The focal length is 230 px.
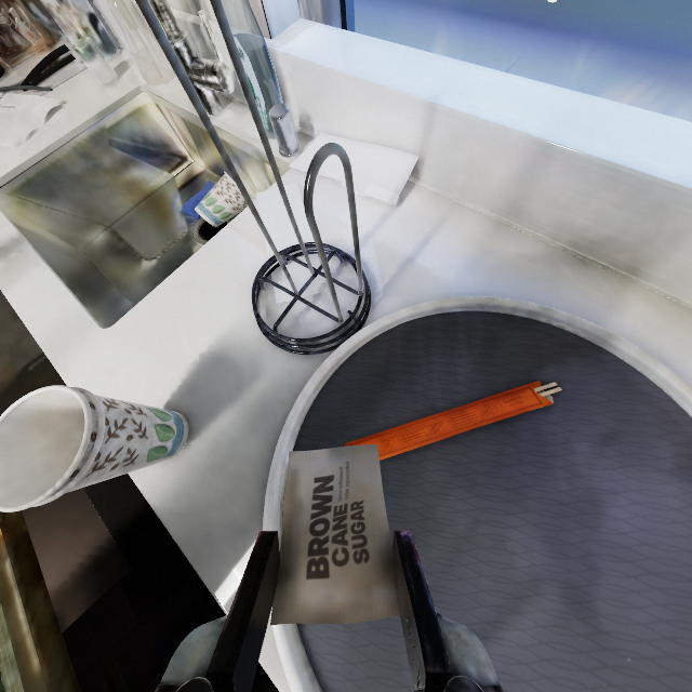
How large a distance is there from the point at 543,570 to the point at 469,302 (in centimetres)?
26.0

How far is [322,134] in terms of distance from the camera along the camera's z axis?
43.2 centimetres

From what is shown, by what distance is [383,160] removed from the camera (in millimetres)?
376

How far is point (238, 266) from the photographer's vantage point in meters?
0.367

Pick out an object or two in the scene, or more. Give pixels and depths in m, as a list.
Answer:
- black wire holder [308, 196]: 0.124 m
- sugar packet [330, 588]: 0.092 m
- tap [221, 69]: 0.418 m

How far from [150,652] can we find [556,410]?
31.26 inches

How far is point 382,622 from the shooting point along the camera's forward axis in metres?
0.201

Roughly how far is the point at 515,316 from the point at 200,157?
95.0 centimetres

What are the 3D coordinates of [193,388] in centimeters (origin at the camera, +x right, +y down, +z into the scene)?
(-20.4, 5.7, 30.8)

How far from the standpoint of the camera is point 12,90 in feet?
2.114

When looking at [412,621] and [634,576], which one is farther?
[634,576]

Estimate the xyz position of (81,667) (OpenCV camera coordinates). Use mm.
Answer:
(-774, 942, 679)

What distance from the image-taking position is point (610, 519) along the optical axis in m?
0.209

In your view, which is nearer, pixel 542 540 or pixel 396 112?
pixel 542 540

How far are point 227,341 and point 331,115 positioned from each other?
419 mm

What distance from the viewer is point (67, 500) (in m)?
1.110

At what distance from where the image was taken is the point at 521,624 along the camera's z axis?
0.631 feet
